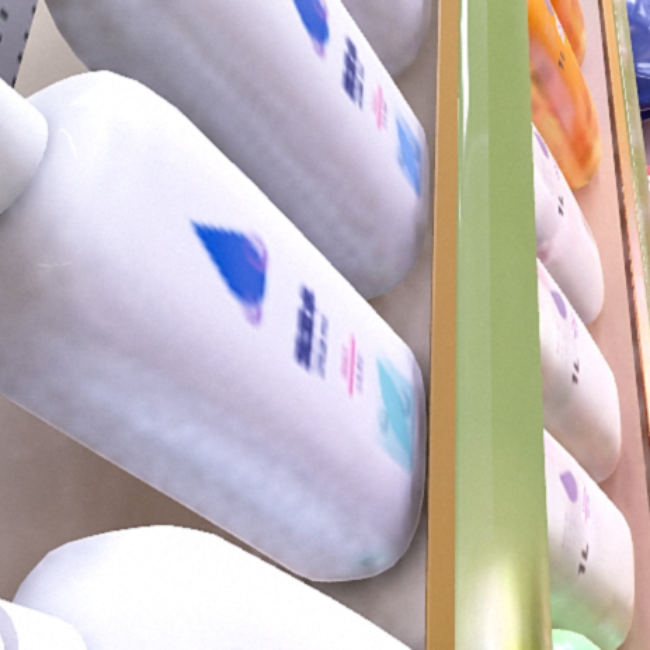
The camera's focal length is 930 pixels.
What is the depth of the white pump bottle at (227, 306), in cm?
27.9
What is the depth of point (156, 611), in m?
0.20
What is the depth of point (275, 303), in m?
0.27
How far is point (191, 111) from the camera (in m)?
0.30
